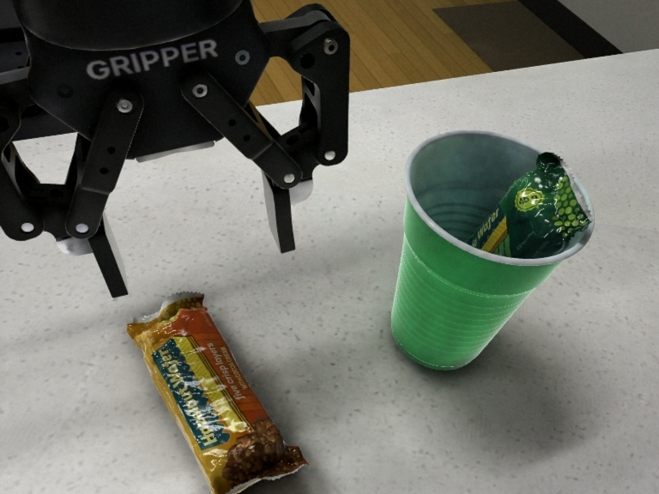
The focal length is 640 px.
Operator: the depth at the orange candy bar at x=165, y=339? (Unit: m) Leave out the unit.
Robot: 0.334
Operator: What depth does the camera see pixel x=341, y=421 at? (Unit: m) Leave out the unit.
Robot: 0.343
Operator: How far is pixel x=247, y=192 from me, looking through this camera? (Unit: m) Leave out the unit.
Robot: 0.451
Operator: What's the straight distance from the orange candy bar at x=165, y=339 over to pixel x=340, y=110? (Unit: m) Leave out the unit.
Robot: 0.160
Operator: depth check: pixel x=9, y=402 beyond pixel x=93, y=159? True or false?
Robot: True
